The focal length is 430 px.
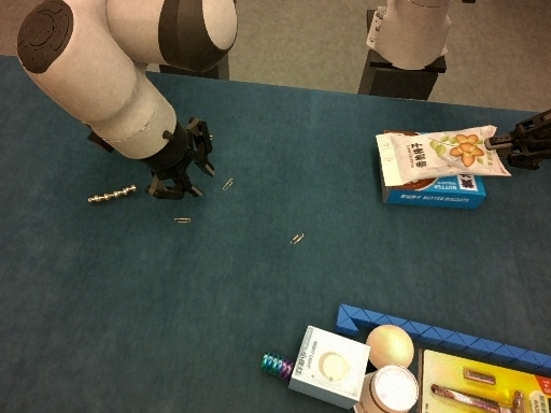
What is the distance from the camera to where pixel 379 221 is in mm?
740

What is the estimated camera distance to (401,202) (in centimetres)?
75.7

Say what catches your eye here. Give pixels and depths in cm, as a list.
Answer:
- beaded rod (96, 198): 72.8 cm
- blue snake puzzle (480, 346): 60.3 cm
- night light box (334, 367): 53.7 cm

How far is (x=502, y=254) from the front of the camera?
71.5 centimetres

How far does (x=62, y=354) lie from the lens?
59.7cm

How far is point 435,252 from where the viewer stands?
711 mm

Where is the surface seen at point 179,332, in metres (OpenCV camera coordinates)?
(-0.139, 0.183, 0.620)

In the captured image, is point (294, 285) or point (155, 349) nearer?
point (155, 349)

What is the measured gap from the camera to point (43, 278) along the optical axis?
657mm

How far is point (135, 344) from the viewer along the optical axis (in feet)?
1.996

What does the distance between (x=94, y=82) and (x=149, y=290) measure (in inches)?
13.63

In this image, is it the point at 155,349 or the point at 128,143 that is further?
the point at 155,349

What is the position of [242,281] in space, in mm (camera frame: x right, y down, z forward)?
(-51, 117, 668)

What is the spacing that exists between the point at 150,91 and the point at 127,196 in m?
0.304

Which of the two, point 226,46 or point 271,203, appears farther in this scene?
point 271,203

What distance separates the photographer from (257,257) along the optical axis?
27.23 inches

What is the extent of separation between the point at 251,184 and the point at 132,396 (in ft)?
1.259

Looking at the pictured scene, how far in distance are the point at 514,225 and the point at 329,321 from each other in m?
0.380
